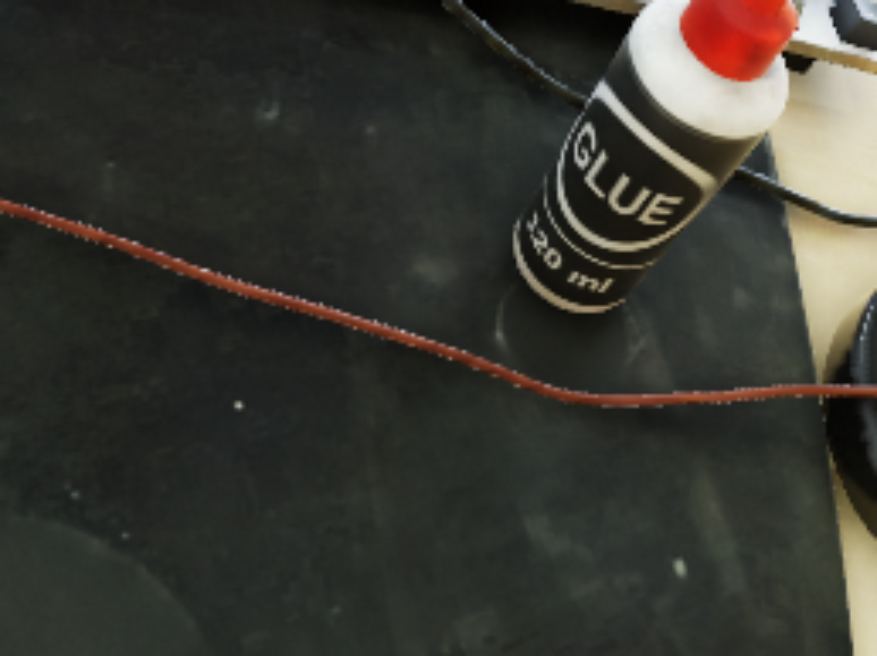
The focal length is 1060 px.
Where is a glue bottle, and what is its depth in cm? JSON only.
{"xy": [603, 243], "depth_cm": 27.9}
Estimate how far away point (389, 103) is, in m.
0.341
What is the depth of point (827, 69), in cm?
39.6
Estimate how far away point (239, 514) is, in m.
0.269
